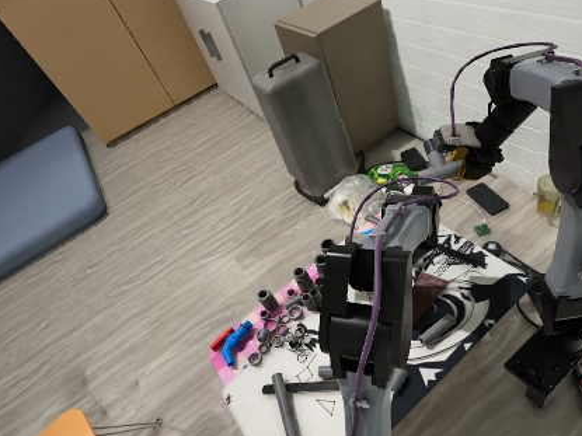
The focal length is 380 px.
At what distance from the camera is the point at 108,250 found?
1837 mm

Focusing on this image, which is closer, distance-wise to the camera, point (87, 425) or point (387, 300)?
point (387, 300)

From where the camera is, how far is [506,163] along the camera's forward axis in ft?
4.140

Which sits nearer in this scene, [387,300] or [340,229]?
[387,300]

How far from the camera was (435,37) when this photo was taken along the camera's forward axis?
1.247 metres

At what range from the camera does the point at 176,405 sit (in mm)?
1161

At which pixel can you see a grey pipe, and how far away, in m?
(281, 386), 0.734 m

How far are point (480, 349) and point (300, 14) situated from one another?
130.8cm

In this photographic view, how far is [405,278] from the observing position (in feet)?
1.217

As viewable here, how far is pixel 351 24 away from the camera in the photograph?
133.9 cm

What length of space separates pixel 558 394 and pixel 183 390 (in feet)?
3.386

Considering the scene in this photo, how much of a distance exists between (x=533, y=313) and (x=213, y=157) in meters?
1.648

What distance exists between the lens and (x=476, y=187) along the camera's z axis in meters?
1.313

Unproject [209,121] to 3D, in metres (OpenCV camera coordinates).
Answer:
(-0.472, -0.571, 2.407)

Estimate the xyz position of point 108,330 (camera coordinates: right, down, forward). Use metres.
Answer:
(-0.667, 0.423, 1.482)

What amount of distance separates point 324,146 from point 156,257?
2.795 feet

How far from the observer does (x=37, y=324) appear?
5.404 feet

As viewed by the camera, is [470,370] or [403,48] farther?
[403,48]
